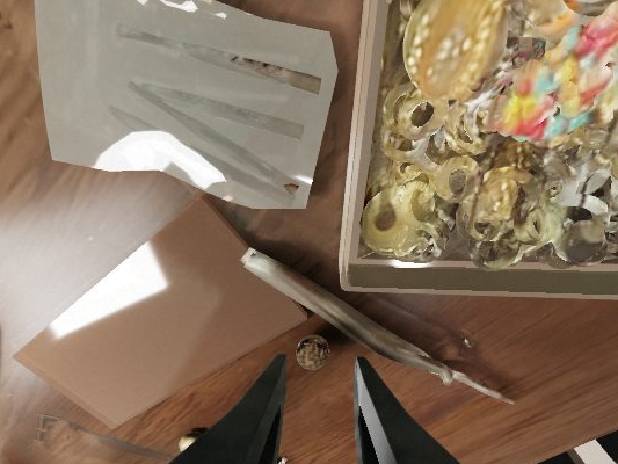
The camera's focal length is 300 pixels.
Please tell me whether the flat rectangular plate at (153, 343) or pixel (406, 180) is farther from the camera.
The farther one is the flat rectangular plate at (153, 343).
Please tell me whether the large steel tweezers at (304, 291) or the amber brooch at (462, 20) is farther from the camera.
The farther one is the large steel tweezers.
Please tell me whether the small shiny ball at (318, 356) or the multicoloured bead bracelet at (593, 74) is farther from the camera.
The farther one is the small shiny ball.
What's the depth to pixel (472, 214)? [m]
Roughly 0.08 meters from the viewpoint.
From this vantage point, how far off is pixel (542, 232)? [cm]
Depth: 7 centimeters.
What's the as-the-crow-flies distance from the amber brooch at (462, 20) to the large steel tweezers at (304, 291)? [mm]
My estimate is 78 millimeters.
